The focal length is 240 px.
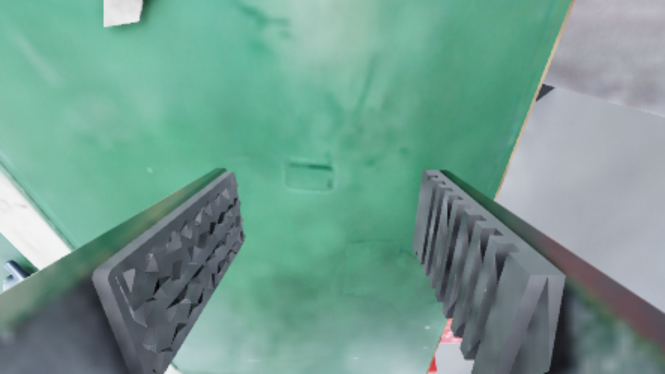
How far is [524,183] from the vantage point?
3.517 feet

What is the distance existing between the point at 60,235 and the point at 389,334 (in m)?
0.286

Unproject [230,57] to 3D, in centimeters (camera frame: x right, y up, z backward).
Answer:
(-4.7, 6.1, -11.0)

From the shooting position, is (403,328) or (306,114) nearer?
(306,114)

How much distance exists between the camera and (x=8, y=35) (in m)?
0.107

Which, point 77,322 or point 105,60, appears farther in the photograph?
point 105,60

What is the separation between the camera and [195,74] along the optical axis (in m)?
0.115

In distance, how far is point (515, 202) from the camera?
112.9cm

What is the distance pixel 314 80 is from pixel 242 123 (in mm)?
45

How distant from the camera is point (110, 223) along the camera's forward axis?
0.556ft

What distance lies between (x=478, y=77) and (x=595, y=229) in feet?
5.569

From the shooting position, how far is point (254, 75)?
11.5 cm

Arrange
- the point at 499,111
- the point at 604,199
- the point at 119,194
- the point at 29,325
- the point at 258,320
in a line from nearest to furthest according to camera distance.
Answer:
the point at 29,325 → the point at 499,111 → the point at 119,194 → the point at 258,320 → the point at 604,199

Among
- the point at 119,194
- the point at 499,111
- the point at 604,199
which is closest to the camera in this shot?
the point at 499,111

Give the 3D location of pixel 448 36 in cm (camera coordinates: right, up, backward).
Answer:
(5.2, 6.7, -10.4)

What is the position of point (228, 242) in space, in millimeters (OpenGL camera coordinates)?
(-26, -14, -62)

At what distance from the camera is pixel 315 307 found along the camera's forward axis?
0.739 ft

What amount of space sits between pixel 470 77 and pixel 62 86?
0.657 feet

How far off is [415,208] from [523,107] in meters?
0.079

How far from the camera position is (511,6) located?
0.098 metres

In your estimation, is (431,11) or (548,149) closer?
(431,11)

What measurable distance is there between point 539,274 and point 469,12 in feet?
0.380

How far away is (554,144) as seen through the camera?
0.964 metres
